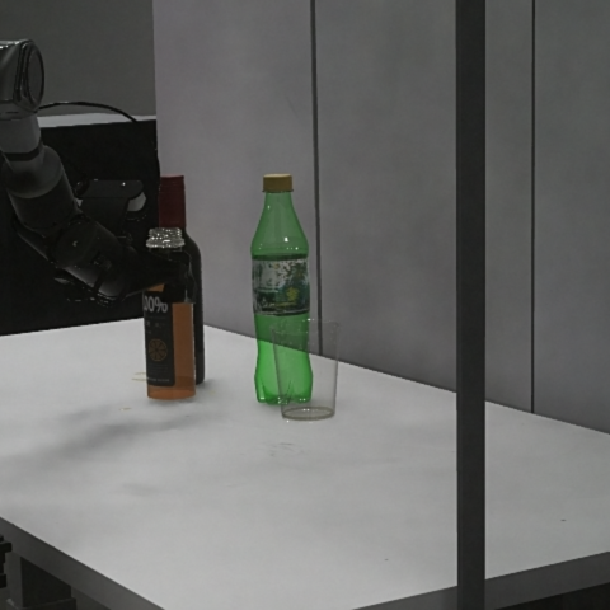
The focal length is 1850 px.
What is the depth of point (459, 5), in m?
1.254
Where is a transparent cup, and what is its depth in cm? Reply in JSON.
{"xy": [313, 392], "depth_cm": 187.7}
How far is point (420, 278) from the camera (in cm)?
203.8
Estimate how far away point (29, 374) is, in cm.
219.3
